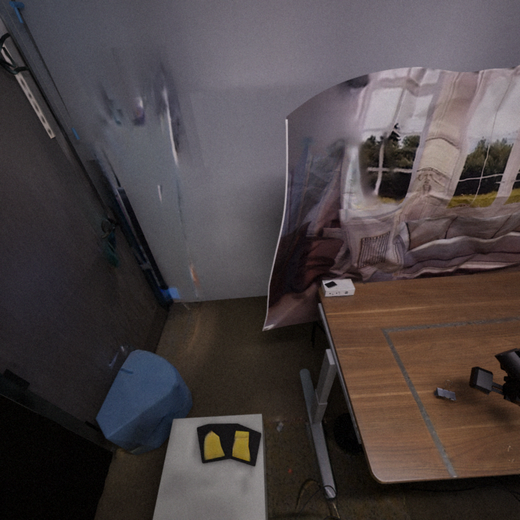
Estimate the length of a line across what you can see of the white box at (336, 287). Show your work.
Actual size ~ 14.9 cm
Edges: (322, 288), (354, 286)
Apparent size = sqrt((354 - 322)**2 + (288 - 286)**2) = 32 px
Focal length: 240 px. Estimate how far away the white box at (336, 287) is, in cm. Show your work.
Distance from the camera = focal length * actual size / apparent size = 240 * 14.9 / 32 = 111.8 cm
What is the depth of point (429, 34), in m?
1.155
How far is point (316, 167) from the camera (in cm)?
83.6
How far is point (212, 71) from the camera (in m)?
1.196
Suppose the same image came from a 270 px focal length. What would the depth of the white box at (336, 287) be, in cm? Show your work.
Distance from the camera = focal length * actual size / apparent size = 270 * 14.9 / 32 = 125.7 cm
